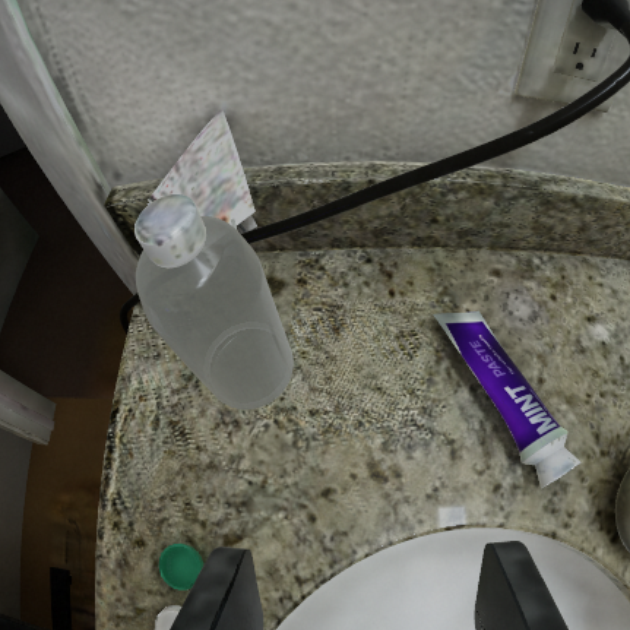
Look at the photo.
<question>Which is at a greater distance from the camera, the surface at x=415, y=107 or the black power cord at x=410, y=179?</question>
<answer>the surface at x=415, y=107</answer>
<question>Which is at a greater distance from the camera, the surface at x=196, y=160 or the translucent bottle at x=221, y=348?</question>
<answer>the surface at x=196, y=160</answer>
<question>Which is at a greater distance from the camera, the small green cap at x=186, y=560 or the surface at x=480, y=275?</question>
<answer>the surface at x=480, y=275</answer>
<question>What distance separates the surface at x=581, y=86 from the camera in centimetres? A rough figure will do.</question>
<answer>about 20 cm</answer>
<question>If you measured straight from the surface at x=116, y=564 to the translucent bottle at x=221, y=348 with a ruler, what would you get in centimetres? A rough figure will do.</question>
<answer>about 19 cm</answer>
